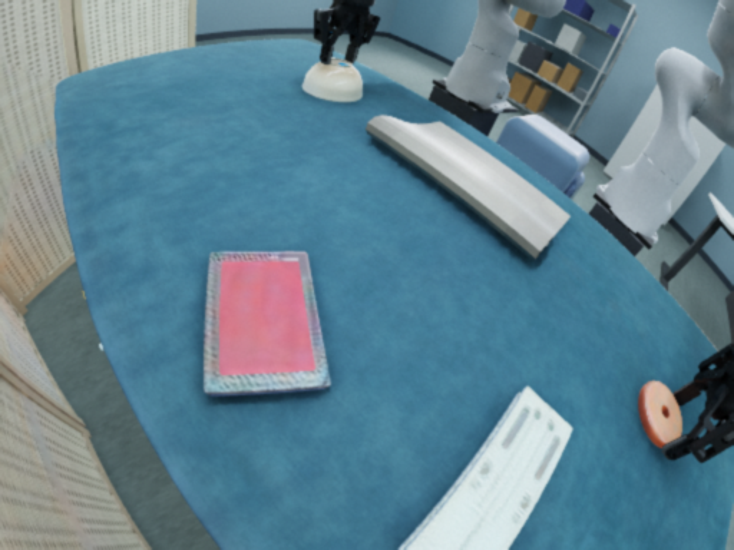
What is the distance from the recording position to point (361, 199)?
0.400 meters

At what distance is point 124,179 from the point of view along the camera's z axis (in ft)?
1.083

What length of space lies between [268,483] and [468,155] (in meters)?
0.534

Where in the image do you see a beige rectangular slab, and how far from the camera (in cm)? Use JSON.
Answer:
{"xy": [449, 156], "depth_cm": 45.5}

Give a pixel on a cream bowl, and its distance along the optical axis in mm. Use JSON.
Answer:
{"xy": [337, 79], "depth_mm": 551}

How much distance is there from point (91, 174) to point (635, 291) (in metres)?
0.788

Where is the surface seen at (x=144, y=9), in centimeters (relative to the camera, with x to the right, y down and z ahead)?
(-69.1, -82.5, 70.9)

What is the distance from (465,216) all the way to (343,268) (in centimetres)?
19.4

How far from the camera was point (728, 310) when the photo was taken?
0.213m

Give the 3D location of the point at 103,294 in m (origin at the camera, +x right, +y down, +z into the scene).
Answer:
(-0.224, 0.016, 0.240)

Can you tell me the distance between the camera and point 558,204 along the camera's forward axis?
54.4 cm

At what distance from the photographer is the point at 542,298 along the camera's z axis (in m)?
0.370

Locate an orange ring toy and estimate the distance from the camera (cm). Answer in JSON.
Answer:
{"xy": [661, 410], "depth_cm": 28.4}

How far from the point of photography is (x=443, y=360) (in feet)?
0.940

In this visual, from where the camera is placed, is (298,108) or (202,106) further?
(298,108)

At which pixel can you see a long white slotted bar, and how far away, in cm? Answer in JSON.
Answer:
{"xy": [535, 433], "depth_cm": 23.9}

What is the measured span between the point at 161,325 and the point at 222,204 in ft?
0.502

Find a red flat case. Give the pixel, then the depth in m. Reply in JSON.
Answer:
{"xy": [280, 344], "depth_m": 0.247}

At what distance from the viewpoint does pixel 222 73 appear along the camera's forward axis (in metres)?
0.578

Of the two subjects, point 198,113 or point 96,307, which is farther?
point 198,113

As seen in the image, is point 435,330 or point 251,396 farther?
point 435,330

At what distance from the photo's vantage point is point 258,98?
1.726ft
